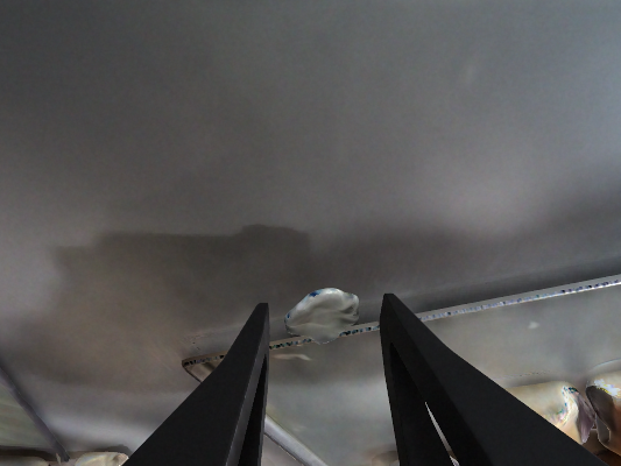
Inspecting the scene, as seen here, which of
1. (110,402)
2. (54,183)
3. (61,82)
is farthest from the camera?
(110,402)

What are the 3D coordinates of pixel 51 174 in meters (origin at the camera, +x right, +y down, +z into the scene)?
(-0.104, -0.024, 0.162)

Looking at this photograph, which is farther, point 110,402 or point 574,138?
point 110,402

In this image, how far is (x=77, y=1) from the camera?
118 mm

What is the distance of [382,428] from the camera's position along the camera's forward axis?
0.360m

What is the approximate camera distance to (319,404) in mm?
323

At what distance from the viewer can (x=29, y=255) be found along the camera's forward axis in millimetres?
197

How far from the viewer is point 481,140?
15.4 cm

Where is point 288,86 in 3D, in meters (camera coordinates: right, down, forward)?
(-0.008, -0.049, 0.138)

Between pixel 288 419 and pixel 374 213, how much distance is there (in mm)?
239

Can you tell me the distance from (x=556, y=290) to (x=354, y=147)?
130mm

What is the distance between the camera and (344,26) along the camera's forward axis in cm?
12.4

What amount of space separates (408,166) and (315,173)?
0.120ft

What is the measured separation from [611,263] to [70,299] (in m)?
0.282

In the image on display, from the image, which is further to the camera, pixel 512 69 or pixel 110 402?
pixel 110 402

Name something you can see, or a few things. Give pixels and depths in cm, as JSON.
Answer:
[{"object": "white scrap", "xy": [318, 325], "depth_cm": 13.2}]

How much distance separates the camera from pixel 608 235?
0.629 ft

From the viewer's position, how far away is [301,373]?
28.4 centimetres
